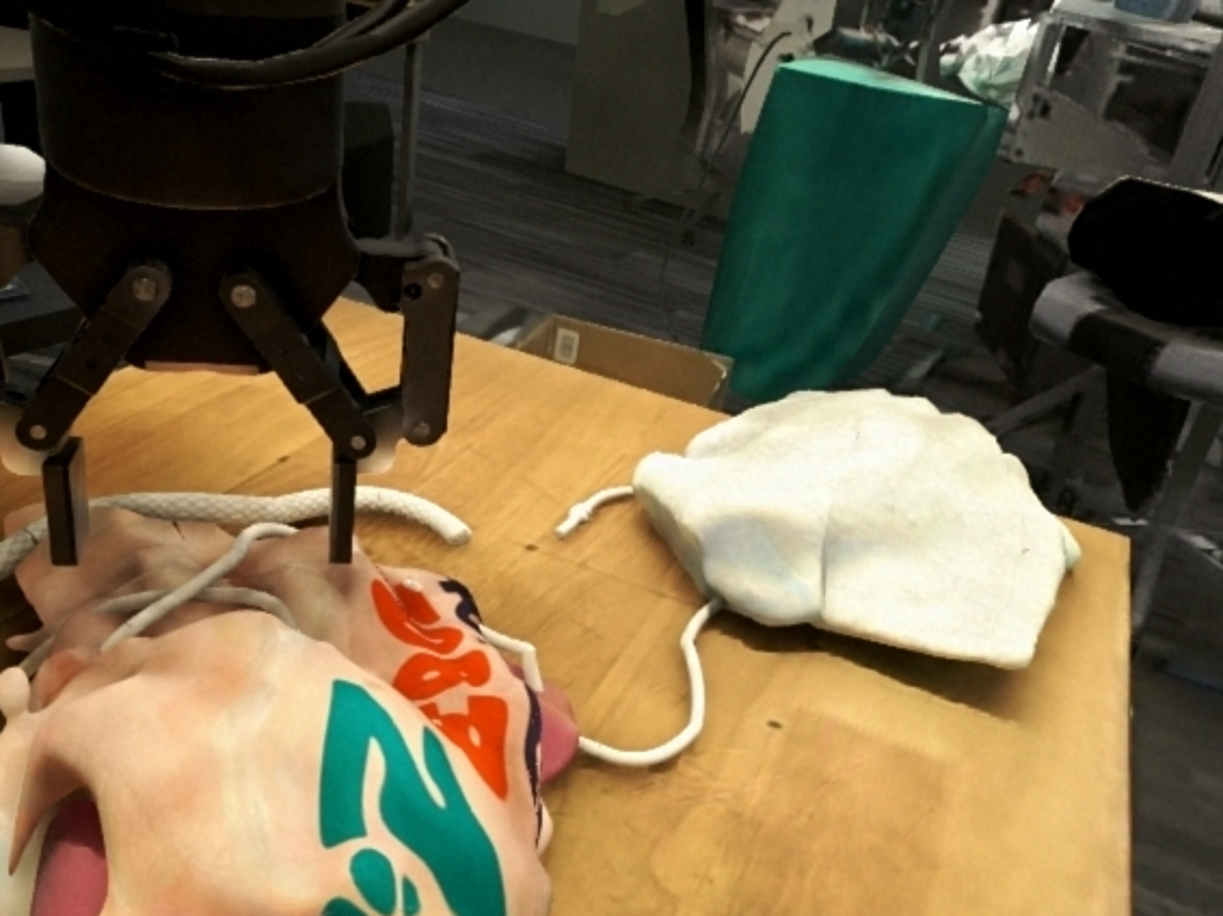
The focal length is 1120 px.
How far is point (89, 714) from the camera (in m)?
0.299
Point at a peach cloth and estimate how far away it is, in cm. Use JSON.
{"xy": [260, 739], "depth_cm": 30.9}
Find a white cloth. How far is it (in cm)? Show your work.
Location: (863, 476)
Opposite edges: (633, 472), (1079, 553)
Apparent span = sqrt((1079 - 633)^2 + (553 - 472)^2) = 453 px
Real span ≈ 24.5 cm
Depth = focal length * real span / apparent span = 1120 * 24.5 / 453 = 60.6 cm
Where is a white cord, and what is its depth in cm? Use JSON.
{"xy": [160, 605], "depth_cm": 39.6}
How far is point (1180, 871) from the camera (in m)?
1.680
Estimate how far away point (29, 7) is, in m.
0.247
